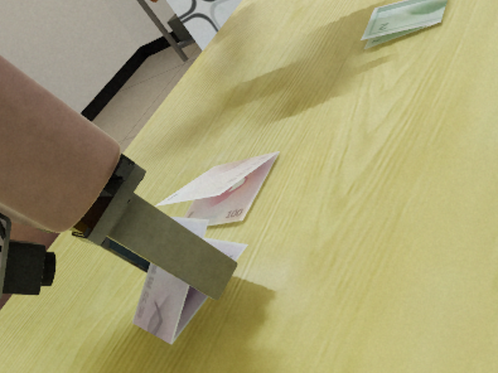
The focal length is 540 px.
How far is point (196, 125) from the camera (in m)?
0.572
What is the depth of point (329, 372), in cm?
25.5
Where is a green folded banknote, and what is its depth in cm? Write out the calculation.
Location: (429, 10)
Endpoints: (364, 30), (447, 0)
Size in the image = sqrt((447 - 364)**2 + (30 - 0)**2) = 88 px
Physical size ~ 7.1 cm
Distance = focal length * physical size / size in the image = 540 * 7.1 / 88 = 43.6 cm
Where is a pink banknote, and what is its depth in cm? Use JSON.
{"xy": [225, 193], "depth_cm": 42.8}
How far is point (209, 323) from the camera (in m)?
0.330
